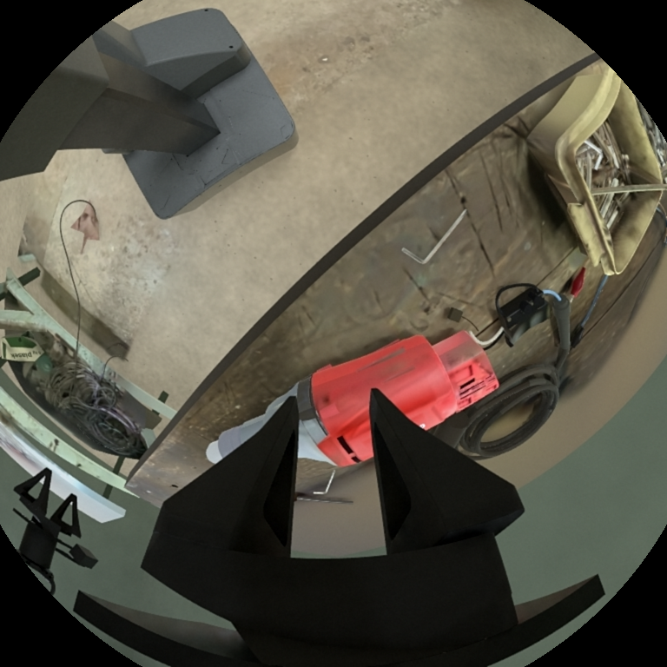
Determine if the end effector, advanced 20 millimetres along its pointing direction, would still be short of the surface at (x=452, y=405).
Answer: Yes.
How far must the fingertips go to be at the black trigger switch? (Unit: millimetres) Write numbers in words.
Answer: One hundred ninety-three millimetres.
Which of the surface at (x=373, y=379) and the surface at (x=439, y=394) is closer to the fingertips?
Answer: The surface at (x=373, y=379).
